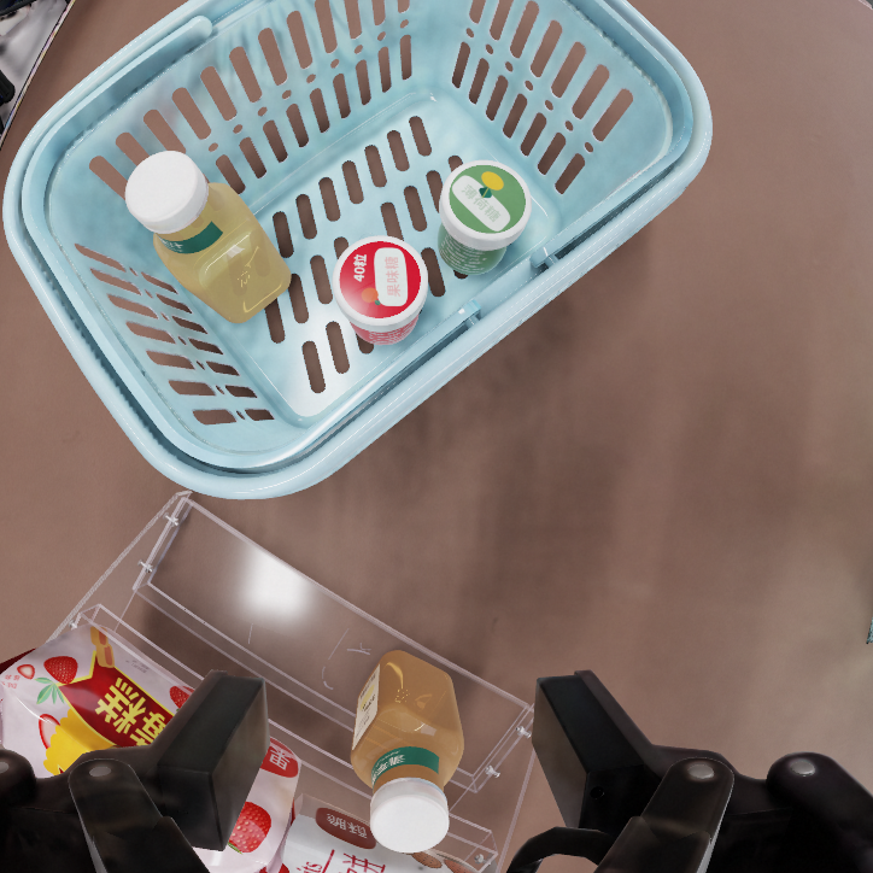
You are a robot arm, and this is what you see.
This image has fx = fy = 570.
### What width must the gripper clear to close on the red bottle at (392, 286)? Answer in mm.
Approx. 55mm.

